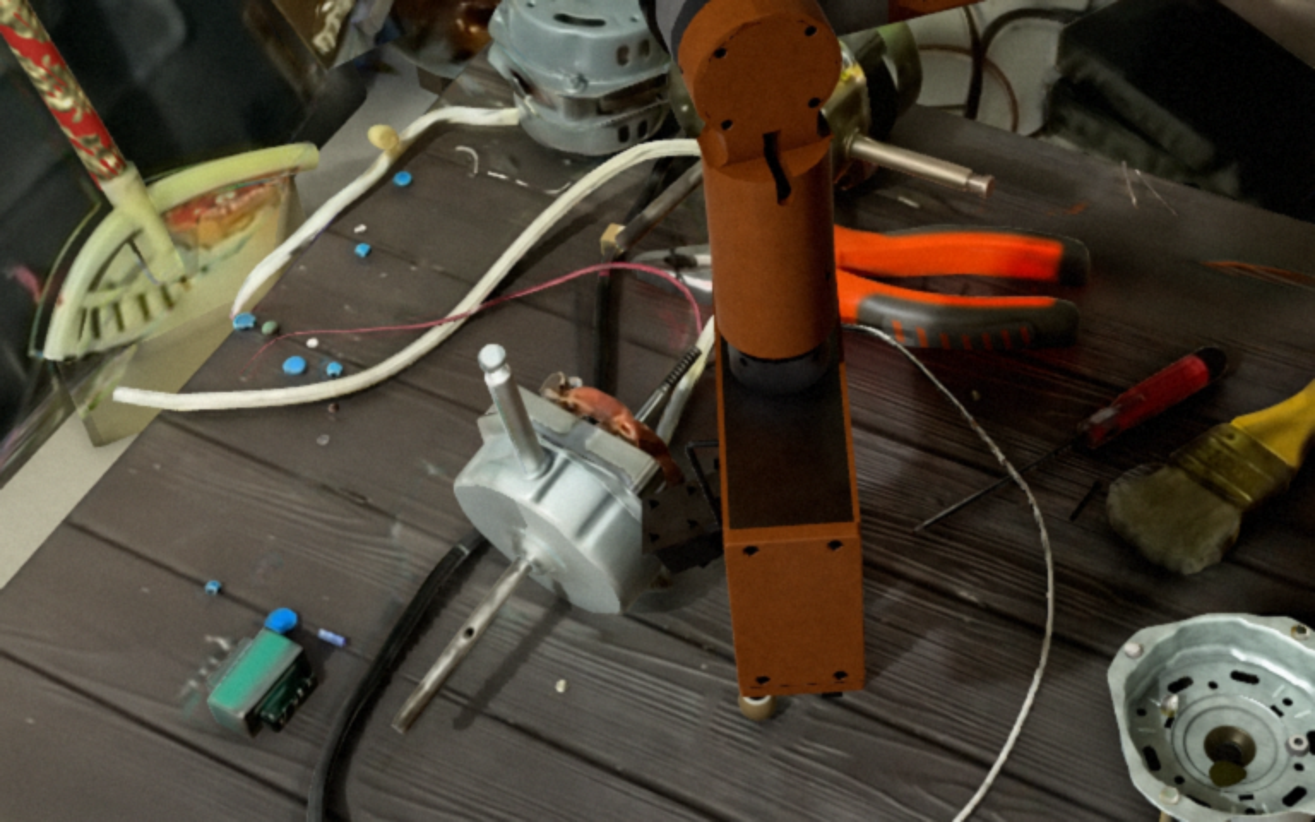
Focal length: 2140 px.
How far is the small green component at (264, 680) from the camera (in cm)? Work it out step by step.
Actual size ≈ 4.5 cm
Opposite edges: (223, 725), (299, 643)
Size in pixels = √((299 - 223)² + (725 - 643)²) = 112 px
Distance = focal length · actual size / size in pixels = 2140 · 4.5 / 112 = 86.0 cm
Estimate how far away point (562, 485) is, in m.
0.828
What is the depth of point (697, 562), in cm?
79.2
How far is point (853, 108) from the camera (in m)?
0.982
